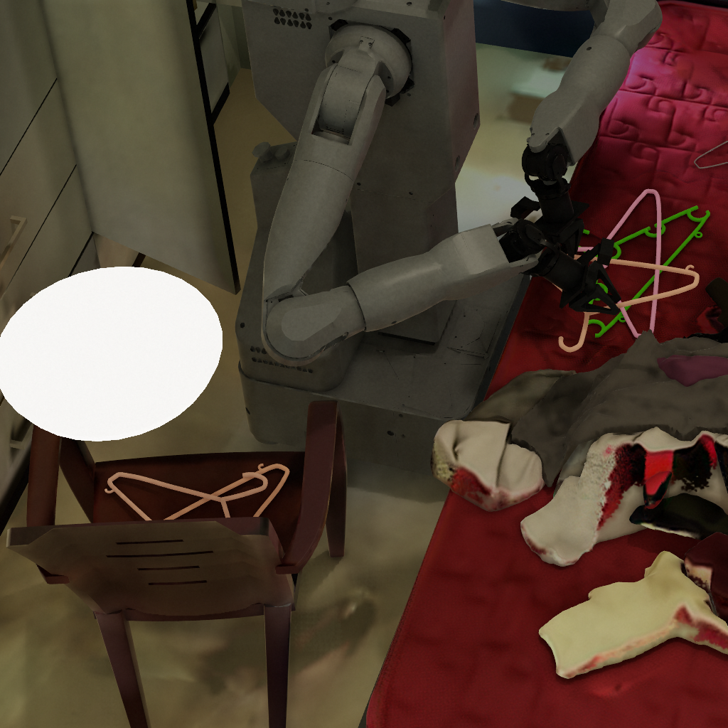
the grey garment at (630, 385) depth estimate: 14.8 feet
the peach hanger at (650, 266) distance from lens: 14.8 feet
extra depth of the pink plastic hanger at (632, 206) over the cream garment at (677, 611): 2.3 feet
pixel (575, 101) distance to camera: 15.0 feet
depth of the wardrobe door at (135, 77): 15.9 feet
